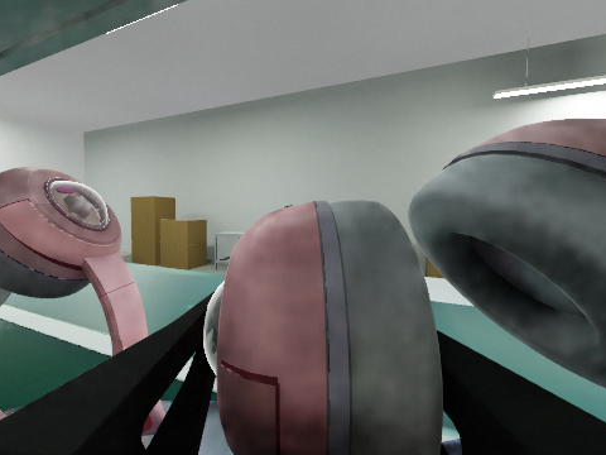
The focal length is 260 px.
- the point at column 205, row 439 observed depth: 238mm
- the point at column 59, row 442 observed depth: 37mm
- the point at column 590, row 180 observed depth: 70mm
